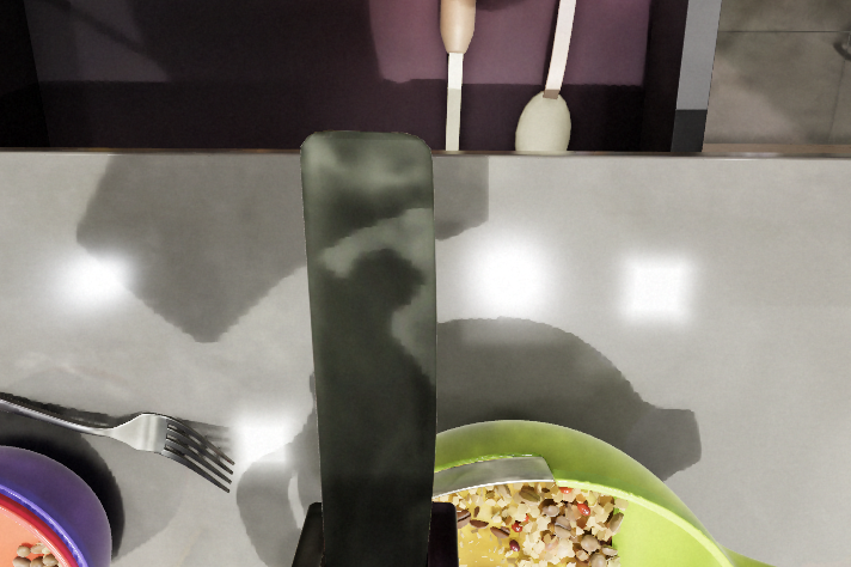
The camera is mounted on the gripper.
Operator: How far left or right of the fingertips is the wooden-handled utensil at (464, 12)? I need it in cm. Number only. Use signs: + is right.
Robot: 2.8
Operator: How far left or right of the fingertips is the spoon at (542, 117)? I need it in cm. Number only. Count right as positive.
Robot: 8.3
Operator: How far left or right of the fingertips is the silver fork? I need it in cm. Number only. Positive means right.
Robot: -15.5
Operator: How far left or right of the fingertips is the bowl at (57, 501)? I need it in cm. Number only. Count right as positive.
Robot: -17.7
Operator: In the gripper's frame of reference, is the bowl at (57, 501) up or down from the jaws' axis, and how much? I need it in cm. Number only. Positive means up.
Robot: -10.1
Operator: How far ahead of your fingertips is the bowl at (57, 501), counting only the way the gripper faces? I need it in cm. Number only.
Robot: 9.6
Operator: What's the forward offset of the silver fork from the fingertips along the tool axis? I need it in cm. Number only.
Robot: 12.9
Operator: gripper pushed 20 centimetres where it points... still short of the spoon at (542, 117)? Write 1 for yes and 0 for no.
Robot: 1
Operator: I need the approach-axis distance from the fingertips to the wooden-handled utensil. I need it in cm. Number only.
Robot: 26.0
